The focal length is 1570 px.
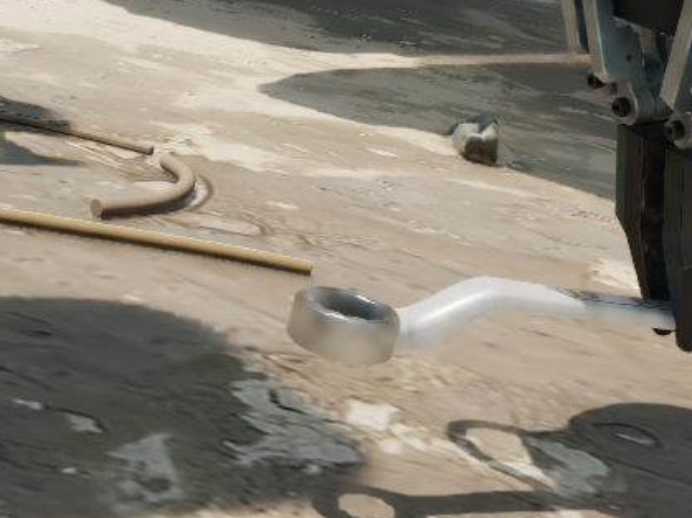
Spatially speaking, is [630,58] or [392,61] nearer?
[630,58]

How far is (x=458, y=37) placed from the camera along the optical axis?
150.7 cm

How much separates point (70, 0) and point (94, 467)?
2.860 ft

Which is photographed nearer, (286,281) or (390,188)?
(286,281)

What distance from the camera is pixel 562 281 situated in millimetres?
675

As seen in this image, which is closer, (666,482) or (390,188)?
(666,482)

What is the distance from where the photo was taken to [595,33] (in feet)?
1.328

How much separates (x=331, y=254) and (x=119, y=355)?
6.88 inches

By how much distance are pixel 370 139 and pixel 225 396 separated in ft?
1.497

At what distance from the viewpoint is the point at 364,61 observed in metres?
1.214

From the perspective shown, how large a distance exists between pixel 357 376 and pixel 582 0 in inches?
6.03

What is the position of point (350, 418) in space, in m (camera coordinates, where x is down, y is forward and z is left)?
(0.047, 0.470, -0.002)

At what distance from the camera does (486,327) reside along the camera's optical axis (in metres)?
0.587

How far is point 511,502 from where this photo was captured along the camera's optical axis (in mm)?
431

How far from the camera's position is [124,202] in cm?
63.8

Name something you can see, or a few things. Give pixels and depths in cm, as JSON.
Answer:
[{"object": "small shiny silver scrap", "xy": [481, 127], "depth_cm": 92.2}, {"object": "silver ring wrench", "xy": [365, 317], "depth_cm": 39.1}, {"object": "curved brown rod", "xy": [147, 149], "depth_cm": 75.2}]

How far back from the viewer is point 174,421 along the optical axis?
44.2 cm

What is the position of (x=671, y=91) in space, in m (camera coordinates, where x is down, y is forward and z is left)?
(-0.041, 0.378, -0.079)
